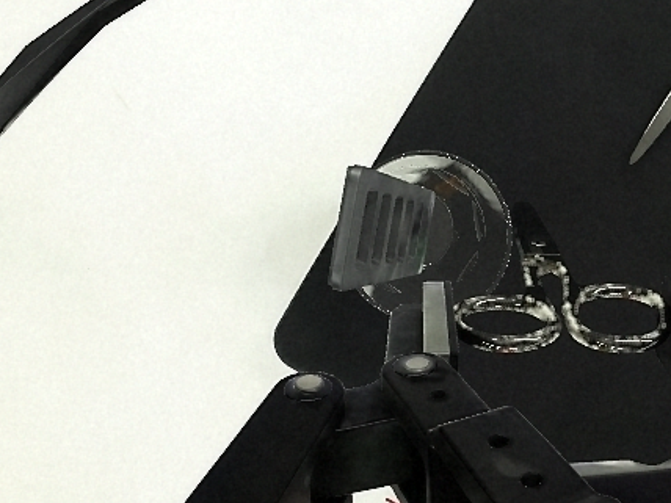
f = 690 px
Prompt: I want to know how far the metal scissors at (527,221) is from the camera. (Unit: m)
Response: It's roughly 0.235 meters from the lens.

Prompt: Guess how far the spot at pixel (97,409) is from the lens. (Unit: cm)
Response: That's 44.4 centimeters.

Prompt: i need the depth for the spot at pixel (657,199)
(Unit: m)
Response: It's 0.415 meters away.

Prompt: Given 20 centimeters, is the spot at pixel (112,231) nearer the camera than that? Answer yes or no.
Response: no

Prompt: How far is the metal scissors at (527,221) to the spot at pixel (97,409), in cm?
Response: 33.2 centimeters

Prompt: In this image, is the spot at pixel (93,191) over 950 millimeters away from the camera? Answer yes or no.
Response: no

